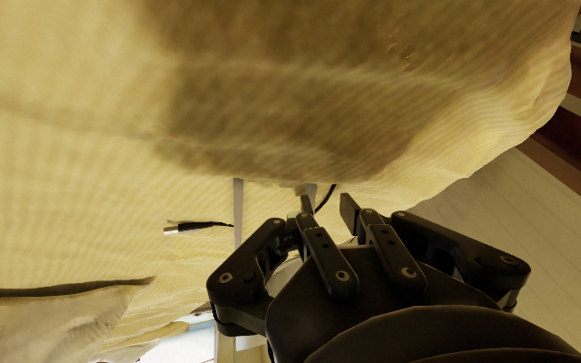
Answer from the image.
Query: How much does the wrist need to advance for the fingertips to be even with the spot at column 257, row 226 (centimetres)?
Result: 3.9
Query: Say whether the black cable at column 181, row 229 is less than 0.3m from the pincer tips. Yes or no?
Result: Yes.
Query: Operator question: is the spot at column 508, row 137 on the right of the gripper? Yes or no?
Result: Yes.
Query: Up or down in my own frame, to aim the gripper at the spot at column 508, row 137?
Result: up
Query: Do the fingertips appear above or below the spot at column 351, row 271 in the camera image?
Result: Above.
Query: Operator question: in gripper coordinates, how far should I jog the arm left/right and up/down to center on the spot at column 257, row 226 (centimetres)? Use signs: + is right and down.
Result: [-6.9, 4.7]
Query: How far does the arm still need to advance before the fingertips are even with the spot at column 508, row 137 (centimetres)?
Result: 1.0
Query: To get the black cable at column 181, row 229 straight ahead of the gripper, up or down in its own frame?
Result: down
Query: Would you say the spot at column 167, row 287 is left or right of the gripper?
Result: left
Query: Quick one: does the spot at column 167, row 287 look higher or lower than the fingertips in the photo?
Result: Lower.
